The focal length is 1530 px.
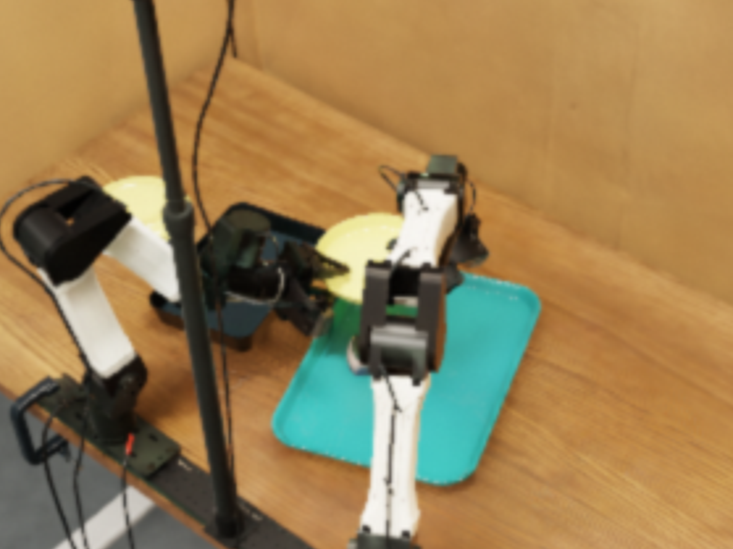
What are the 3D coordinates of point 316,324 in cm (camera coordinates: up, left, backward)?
(-7.0, 7.0, -212.3)

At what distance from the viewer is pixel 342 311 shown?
2.33 metres

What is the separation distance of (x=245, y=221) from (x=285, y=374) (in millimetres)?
279

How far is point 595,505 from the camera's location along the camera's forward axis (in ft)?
6.71

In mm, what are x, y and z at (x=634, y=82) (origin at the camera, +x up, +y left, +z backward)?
(274, -383, -2193)

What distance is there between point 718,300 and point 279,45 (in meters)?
0.91

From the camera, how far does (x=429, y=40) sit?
96.16 inches

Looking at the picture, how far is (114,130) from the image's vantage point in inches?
105.88

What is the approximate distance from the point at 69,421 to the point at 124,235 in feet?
1.22

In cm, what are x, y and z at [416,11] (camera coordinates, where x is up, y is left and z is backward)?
(41.5, -7.9, -242.5)

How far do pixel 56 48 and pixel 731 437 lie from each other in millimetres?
1245

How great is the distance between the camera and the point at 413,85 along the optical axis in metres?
2.53

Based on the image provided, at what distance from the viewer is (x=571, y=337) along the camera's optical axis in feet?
7.46

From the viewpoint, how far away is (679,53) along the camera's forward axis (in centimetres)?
210.7

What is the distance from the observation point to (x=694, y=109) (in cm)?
214.3

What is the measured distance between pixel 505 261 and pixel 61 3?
0.83 m

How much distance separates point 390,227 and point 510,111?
0.29 m

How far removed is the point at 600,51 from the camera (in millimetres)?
2204
